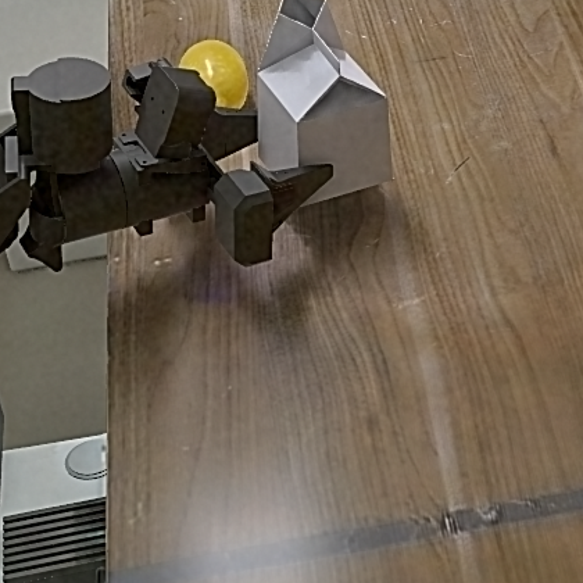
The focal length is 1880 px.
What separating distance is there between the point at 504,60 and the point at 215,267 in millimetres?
342

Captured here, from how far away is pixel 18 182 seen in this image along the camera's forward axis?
1.301 meters

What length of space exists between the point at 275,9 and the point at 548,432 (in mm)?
618

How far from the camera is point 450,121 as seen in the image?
152.8 cm

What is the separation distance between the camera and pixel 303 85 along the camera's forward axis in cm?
137.4

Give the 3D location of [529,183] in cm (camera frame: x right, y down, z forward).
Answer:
(18.4, -8.3, 144.6)

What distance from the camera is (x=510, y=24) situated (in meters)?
1.633

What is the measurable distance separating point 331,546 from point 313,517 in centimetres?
2.9

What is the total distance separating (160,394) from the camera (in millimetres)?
1315

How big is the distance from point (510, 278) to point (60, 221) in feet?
1.059

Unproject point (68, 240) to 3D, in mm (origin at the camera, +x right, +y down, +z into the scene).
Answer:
(-157, -36, 1350)

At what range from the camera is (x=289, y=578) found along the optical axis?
45.92 inches

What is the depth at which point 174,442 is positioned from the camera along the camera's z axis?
127.6 centimetres

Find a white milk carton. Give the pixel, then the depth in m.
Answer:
[339,125], 1.376 m

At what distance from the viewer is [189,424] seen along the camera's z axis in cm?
128.8
